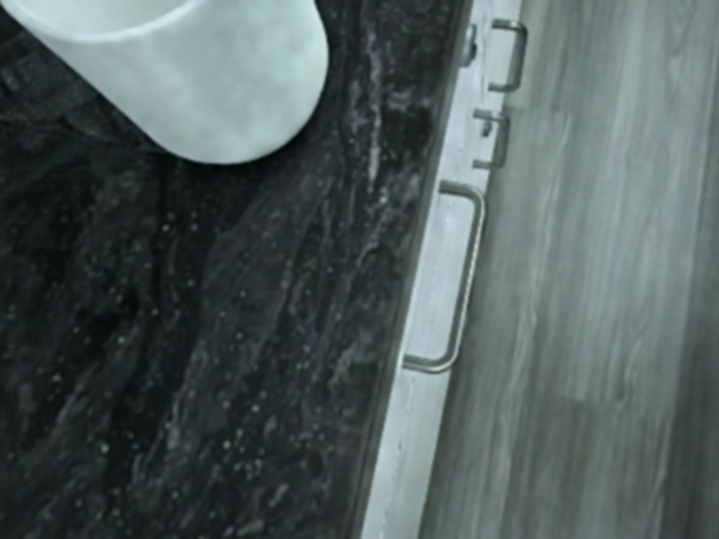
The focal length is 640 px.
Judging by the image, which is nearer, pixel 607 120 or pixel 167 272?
pixel 167 272

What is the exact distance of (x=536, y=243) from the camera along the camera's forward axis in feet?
3.600

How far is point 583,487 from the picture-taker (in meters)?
0.998

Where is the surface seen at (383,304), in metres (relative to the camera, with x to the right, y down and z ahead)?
(0.008, 0.012, 0.225)

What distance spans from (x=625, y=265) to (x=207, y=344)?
3.191 feet

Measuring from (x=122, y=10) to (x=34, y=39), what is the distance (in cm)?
6.8

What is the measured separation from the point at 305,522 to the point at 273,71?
0.475 ft

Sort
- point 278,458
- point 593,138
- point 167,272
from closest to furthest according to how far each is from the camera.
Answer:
point 278,458, point 167,272, point 593,138

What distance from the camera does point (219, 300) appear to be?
234 millimetres

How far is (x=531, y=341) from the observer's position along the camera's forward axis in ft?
3.482

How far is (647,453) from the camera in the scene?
0.993 m

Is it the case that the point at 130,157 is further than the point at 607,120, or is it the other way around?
the point at 607,120

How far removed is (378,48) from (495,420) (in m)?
0.888

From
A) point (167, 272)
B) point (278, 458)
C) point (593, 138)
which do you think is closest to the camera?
point (278, 458)

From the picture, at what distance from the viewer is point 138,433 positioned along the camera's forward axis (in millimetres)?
227

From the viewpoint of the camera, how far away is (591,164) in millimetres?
1113

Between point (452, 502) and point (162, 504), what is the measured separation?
883 mm

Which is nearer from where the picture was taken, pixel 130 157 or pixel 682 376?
pixel 130 157

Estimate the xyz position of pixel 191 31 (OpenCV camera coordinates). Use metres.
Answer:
(-0.042, -0.060, 0.162)

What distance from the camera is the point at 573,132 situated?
113.2cm

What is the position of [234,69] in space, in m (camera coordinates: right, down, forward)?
(-0.036, -0.057, 0.184)

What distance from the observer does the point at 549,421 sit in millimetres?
1028

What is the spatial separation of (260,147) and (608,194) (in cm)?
99.0
